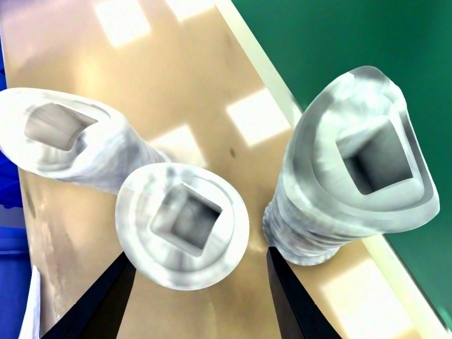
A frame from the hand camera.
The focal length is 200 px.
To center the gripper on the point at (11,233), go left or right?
left
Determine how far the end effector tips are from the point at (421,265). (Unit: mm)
220 millimetres
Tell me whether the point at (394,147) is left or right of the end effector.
right
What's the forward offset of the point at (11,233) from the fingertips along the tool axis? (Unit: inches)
2.6 inches
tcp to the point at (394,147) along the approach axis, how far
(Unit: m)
0.011 metres
